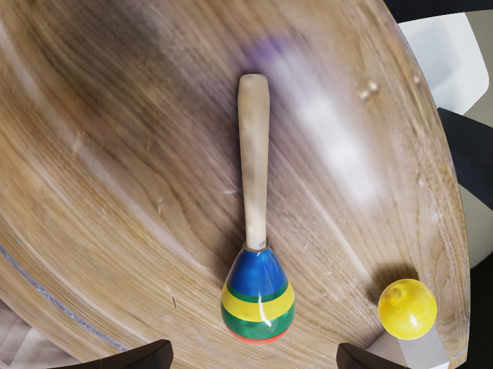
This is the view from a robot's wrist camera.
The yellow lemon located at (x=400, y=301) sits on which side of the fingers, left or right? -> right
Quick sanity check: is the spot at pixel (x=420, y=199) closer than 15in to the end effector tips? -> yes
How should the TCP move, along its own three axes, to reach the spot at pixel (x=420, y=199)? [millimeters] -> 127mm to the right, 53mm up, 87mm forward
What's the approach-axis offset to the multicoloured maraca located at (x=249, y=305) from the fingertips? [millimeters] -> 57mm
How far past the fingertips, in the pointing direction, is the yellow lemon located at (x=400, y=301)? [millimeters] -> 83mm
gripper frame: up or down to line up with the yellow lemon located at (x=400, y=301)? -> down
